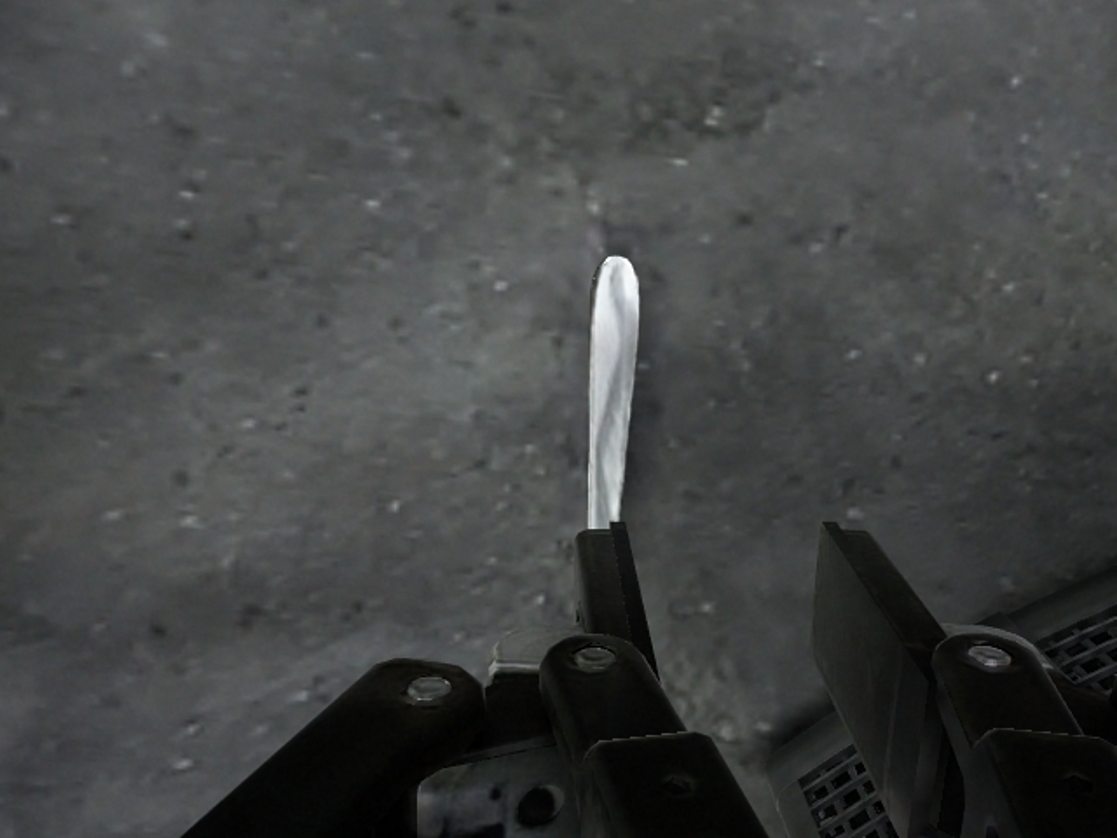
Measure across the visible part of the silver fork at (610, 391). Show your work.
Real size ≈ 1.1 cm
Opposite edges: (590, 391), (633, 393)
Size in pixels = √((633 - 590)² + (393 - 391)²) = 43 px
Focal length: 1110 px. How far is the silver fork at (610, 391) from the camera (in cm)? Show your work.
Depth = focal length · real size / size in pixels = 1110 · 1.1 / 43 = 28.4 cm
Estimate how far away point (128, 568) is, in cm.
29.1
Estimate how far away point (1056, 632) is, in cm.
29.2
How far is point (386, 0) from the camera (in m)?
0.255
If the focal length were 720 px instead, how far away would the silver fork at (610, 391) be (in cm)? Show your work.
Depth = focal length · real size / size in pixels = 720 · 1.1 / 43 = 18.4 cm
